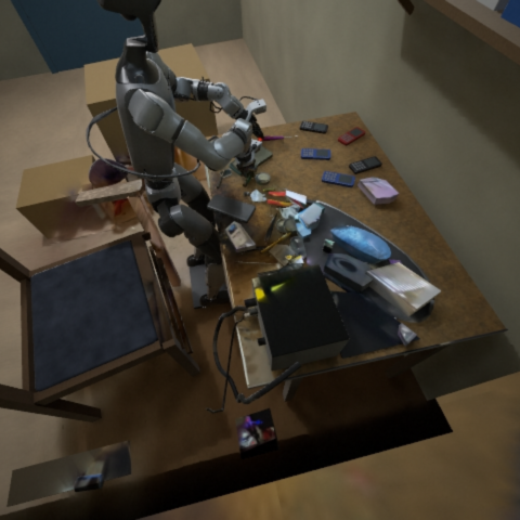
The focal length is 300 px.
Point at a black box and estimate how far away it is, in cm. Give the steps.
Location: (295, 295)
Opposite edges: (283, 272), (305, 362)
Size in the image = sqrt((305 - 283)**2 + (362 - 272)**2) = 93 px
Physical size ~ 22.2 cm
Depth = focal length * physical size / size in the image = 300 * 22.2 / 93 = 71.6 cm
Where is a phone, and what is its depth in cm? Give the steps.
Location: (332, 180)
Opposite edges: (323, 176), (354, 182)
Size in the image = sqrt((354 - 323)**2 + (182 - 176)**2) = 32 px
Physical size ~ 10.9 cm
Depth = focal length * physical size / size in the image = 300 * 10.9 / 32 = 102.2 cm
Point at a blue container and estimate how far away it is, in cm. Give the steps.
Location: (346, 238)
Opposite edges: (333, 227), (387, 258)
Size in the image = sqrt((387 - 333)**2 + (258 - 227)**2) = 62 px
Physical size ~ 17.3 cm
Depth = focal length * physical size / size in the image = 300 * 17.3 / 62 = 83.7 cm
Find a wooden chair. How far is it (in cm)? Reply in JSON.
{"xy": [75, 309], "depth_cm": 112.4}
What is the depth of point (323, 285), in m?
0.718
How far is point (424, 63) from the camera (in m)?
0.914
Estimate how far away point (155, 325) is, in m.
1.077
